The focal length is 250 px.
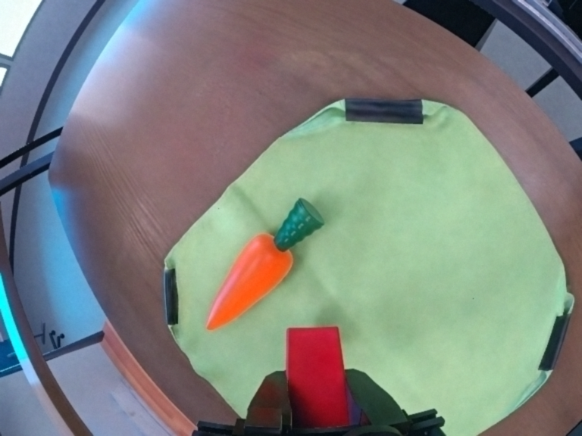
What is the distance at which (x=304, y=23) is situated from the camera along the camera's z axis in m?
0.159

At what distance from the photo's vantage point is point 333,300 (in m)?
0.154

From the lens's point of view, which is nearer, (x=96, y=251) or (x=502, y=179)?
(x=502, y=179)

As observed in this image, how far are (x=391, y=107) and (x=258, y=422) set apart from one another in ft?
0.554

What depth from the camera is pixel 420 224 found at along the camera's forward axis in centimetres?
13.9

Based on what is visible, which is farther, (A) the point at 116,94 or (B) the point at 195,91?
(A) the point at 116,94

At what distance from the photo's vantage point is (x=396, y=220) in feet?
0.469

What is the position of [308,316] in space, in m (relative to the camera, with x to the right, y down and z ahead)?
(0.011, 0.066, 0.160)

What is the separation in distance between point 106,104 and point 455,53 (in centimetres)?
36.6

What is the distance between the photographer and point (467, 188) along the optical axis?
12.9 cm

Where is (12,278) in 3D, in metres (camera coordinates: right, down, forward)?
(-0.258, 0.056, 0.124)

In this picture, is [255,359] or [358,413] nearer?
[358,413]

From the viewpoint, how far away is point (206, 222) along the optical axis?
0.182m

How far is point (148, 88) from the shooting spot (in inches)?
8.20

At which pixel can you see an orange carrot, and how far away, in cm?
(267, 250), 14.1 cm

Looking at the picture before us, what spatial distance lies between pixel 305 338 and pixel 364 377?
0.127ft

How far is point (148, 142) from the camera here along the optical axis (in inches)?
8.08

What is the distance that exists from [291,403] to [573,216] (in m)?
0.224
